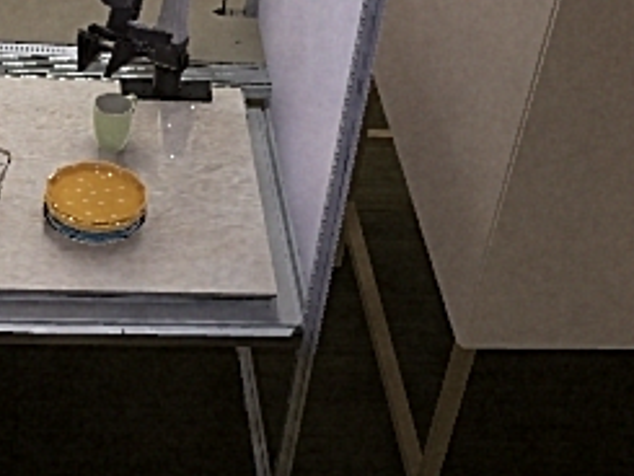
Depth estimate for the clear cup seen at (x=177, y=128), please.
=> 3.22 metres or so.
Judge whether the light green mug seen at (x=107, y=115) lies more than 5 metres away from the camera.
=> No.
Using depth, how far is the clear cup seen at (x=177, y=128) from the light green mug seen at (x=107, y=115)?
=> Approximately 0.14 metres.
The orange scalloped plate seen at (x=99, y=195) from the surface at (x=187, y=73), distance?
=> I'd say 0.59 metres.
What's the depth to the surface at (x=187, y=73)?
=> 3.55 metres from the camera.
What's the range from the camera to the surface at (x=34, y=254)?
=> About 2.98 metres.
Tell me how far into the scene the surface at (x=109, y=236) sits, measured from the camera.
=> Close to 2.99 metres.
